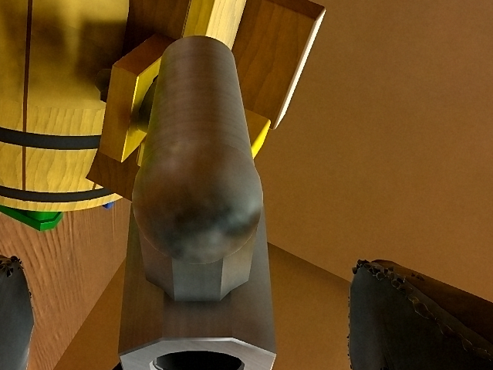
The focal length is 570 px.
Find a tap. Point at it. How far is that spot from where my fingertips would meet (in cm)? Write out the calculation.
Where the fingertips would meet: at (190, 302), depth ≈ 7.6 cm
Tap: at (192, 154), depth ≈ 6.1 cm
Ahead = object depth − fingertip depth = 6.1 − 7.6 = -1.5 cm
Right of the fingertips ≈ 0.0 cm
Down from the fingertips ≈ -2.0 cm
Total distance = √(ahead² + right² + down²) = √((-1.5)² + 0.0² + (-2.0)²) = 2.5 cm
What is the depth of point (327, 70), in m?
0.679
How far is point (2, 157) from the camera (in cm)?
19.8
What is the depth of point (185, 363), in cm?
8.3
